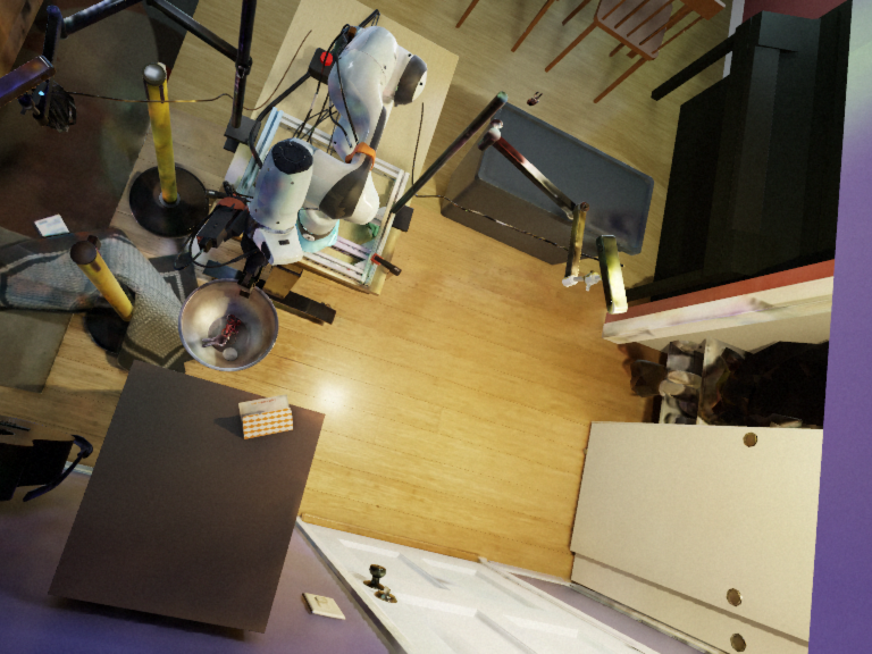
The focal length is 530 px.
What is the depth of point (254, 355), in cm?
111.5
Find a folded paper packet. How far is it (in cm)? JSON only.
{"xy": [271, 417], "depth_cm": 98.6}
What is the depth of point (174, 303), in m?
2.259
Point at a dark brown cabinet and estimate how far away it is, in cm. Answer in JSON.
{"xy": [212, 546], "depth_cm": 94.8}
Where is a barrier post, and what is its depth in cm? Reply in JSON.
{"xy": [152, 195], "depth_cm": 239.6}
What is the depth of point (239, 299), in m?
1.143
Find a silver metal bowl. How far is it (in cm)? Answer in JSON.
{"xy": [251, 349], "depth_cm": 113.2}
